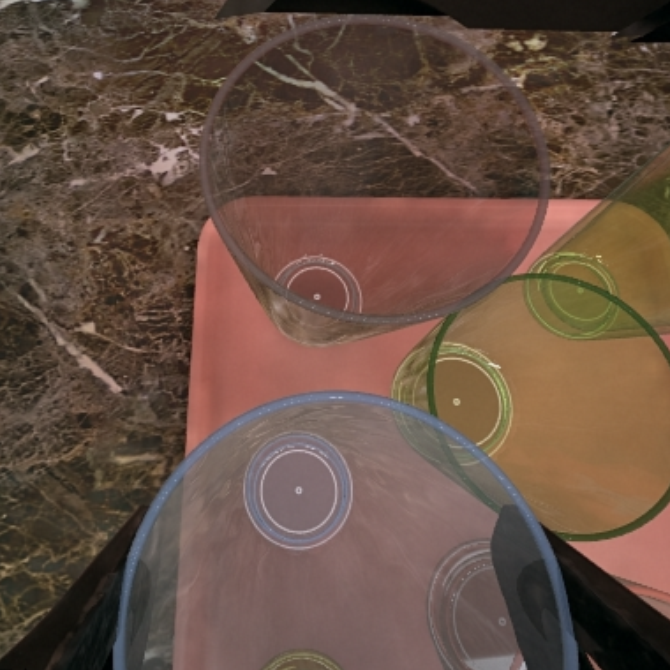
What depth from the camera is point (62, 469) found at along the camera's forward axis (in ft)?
0.67

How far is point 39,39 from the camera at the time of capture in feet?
0.78

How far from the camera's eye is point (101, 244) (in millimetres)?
225

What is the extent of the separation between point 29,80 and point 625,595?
0.36 m

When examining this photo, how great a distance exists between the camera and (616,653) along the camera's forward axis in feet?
0.26

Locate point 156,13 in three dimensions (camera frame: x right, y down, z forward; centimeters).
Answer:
(-12.9, -22.9, 25.5)

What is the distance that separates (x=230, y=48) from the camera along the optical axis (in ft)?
0.85

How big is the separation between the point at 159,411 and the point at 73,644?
6.63 inches

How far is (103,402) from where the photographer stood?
21.2cm

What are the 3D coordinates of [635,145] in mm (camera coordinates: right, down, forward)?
(185, -126, 291)

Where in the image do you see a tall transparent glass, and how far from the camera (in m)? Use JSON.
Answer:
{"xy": [330, 166], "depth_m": 0.160}

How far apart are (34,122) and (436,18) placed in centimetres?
28.2

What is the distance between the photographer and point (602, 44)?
0.993 feet

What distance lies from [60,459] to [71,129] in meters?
0.20

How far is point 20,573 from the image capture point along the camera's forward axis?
19.4cm
